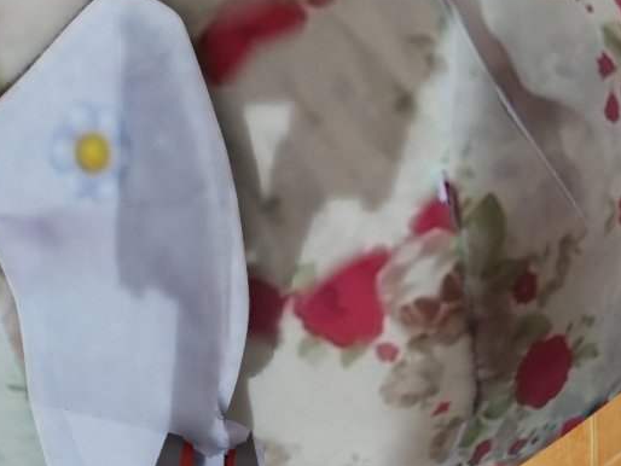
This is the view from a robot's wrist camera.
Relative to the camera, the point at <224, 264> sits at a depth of 5 in.
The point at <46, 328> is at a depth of 5 in.
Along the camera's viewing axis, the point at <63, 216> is 5 in out.
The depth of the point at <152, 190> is 5 in.
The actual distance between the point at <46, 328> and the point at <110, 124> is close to 3 in.
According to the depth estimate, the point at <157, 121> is 5 in from the camera.
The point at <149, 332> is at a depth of 5 in.
